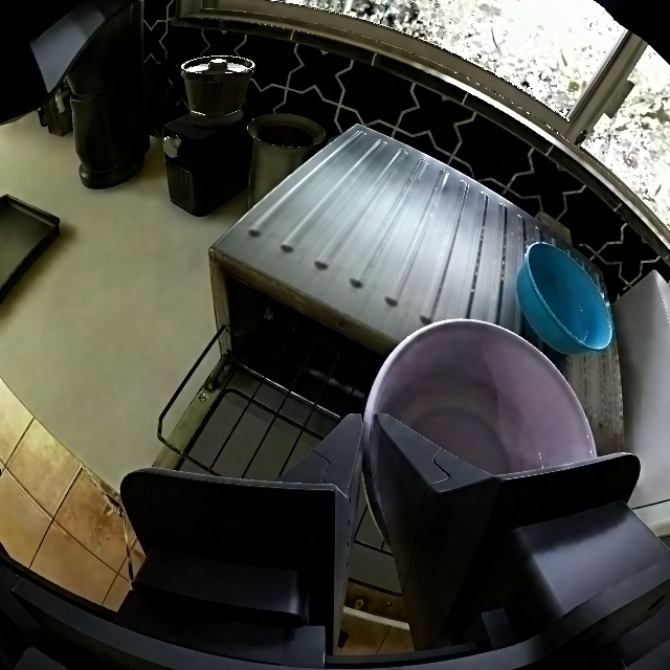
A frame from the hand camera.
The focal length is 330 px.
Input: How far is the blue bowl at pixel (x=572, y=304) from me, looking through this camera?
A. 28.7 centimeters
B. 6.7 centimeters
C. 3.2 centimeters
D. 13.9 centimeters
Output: A.
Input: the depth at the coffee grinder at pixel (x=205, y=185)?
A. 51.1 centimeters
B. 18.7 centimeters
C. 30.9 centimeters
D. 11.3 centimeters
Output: A.
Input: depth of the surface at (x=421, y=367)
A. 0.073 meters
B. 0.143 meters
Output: B.
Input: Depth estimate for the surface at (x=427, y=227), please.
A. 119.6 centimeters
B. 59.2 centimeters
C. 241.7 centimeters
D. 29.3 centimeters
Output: D.
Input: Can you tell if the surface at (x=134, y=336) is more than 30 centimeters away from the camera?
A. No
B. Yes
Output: B.
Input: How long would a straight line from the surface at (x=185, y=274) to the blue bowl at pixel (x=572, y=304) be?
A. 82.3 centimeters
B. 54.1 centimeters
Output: B.
